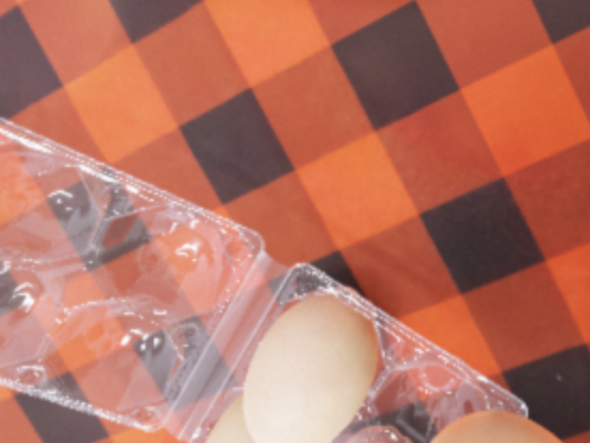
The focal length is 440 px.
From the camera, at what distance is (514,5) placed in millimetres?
138

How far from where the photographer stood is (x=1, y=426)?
32.9 centimetres

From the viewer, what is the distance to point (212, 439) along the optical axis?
0.663 feet

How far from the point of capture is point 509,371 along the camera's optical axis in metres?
0.192

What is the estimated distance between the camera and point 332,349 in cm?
16.5

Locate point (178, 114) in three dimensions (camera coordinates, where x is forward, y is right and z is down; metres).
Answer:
(0.218, -0.046, -0.051)

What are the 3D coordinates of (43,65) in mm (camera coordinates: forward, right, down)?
(239, -105, -77)

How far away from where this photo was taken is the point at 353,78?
0.177m

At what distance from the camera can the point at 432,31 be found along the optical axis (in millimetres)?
155

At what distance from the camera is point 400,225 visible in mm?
190

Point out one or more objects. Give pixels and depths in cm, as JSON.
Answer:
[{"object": "egg", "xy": [317, 334], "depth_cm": 16.8}]
